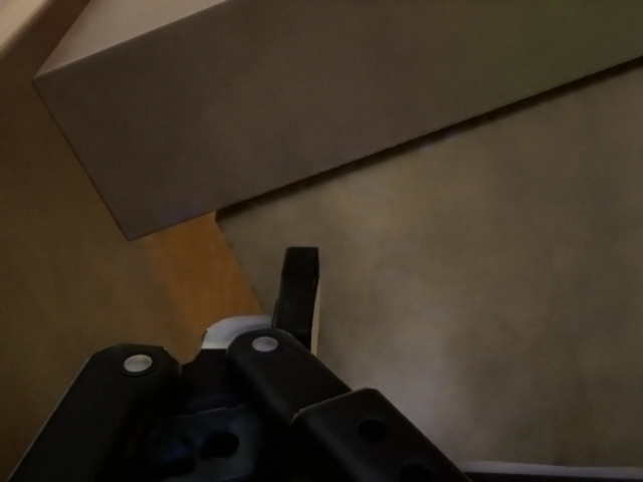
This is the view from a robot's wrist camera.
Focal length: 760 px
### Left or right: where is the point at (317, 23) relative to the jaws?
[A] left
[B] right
[A]

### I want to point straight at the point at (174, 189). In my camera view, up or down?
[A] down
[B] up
[B]

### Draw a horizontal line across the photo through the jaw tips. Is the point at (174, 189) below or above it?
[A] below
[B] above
[B]

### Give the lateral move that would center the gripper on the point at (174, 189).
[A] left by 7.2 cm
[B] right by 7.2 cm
[A]

